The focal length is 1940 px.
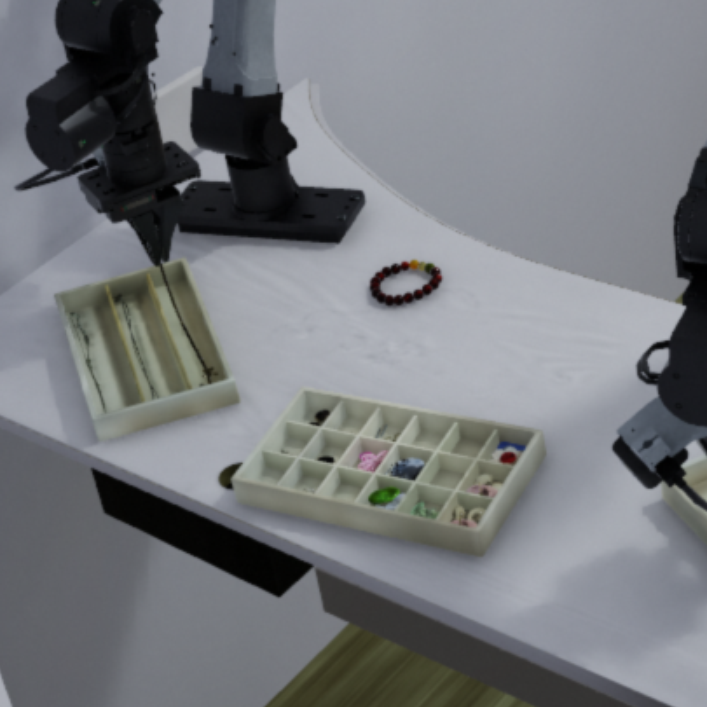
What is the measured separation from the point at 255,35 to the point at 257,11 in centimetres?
2.4

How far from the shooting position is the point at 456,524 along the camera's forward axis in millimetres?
1544

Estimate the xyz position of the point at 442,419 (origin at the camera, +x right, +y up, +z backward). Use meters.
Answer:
(0.077, -0.057, -1.664)

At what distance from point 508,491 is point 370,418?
0.163 metres

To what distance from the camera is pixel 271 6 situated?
1.892m

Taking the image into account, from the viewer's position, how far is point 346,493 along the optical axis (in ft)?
5.351

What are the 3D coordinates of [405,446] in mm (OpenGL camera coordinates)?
(44, -78, -1642)

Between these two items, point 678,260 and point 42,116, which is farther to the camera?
point 42,116

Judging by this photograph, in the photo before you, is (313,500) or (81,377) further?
(81,377)

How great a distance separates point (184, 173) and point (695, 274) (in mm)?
611

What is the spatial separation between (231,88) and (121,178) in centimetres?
16.5

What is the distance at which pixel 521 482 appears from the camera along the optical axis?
5.236ft

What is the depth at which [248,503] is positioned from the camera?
5.385 feet

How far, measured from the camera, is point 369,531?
1.590 m

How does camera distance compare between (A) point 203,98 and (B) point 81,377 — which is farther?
(A) point 203,98

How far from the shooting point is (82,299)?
1921 mm

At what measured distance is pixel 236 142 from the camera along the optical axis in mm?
1897

